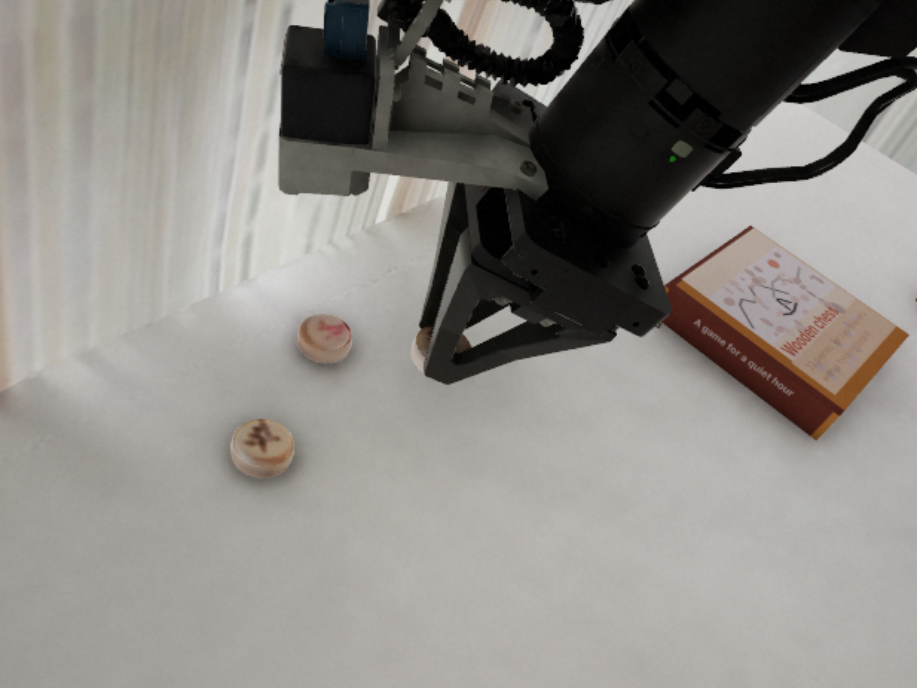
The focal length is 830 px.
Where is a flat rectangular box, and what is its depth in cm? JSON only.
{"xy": [734, 309], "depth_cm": 47.6}
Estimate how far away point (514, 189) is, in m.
0.275
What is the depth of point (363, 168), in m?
0.276
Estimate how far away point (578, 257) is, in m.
0.270
